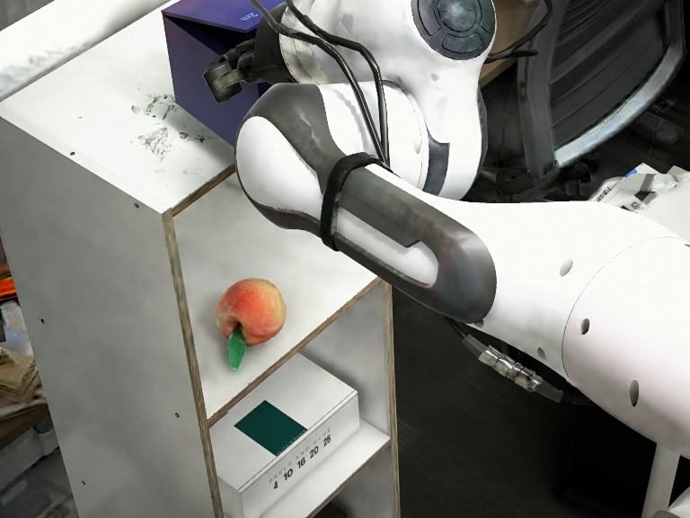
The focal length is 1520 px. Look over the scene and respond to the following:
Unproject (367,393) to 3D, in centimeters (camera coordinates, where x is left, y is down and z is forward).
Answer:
(-2.8, 17.0, 192.7)

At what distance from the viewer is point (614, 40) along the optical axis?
9.374 feet

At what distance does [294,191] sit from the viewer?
1014mm

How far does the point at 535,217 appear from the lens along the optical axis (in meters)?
0.918

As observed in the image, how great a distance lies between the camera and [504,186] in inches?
108.73

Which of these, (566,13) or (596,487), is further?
(596,487)

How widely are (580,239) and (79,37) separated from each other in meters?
0.312

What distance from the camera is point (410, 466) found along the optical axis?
2921 mm

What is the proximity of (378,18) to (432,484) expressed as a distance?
6.379 feet

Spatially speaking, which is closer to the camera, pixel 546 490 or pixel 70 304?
pixel 70 304

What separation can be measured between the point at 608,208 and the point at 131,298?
0.710 metres

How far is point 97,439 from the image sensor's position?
181.2 centimetres

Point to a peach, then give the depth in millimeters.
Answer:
(250, 321), 1621 millimeters

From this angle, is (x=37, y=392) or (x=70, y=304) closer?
(x=70, y=304)

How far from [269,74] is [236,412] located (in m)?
0.777

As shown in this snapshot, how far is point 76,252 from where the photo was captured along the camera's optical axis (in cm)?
155.4

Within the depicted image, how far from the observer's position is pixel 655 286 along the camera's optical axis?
852 millimetres

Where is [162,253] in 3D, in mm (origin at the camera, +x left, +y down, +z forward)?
(171, -5, 1423)
